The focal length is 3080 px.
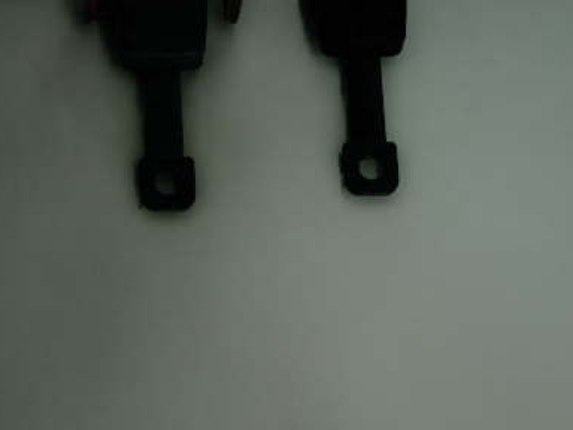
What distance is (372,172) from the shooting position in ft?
5.295

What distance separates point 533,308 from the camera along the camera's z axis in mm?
1587

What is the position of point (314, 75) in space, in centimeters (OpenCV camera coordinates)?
(1.5, -7.4, 163.7)

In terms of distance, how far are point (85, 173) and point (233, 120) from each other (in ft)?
0.277

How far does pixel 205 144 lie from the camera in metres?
1.612

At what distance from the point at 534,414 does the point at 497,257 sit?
0.089 meters

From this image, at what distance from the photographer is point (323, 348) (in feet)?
5.134

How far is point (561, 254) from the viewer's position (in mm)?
1602

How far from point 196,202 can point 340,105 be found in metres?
0.098

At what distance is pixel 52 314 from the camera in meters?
1.559

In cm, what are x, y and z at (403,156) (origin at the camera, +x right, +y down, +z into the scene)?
(6.2, -3.1, 162.0)

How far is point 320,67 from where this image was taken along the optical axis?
1640 millimetres

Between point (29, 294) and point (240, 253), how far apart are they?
11.1 cm

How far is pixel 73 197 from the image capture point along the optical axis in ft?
5.217

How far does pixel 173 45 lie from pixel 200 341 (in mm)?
161

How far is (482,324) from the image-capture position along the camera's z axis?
1.580 meters

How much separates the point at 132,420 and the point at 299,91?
21.0 centimetres

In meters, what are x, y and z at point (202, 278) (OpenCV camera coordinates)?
(-0.043, 0.032, 1.576)
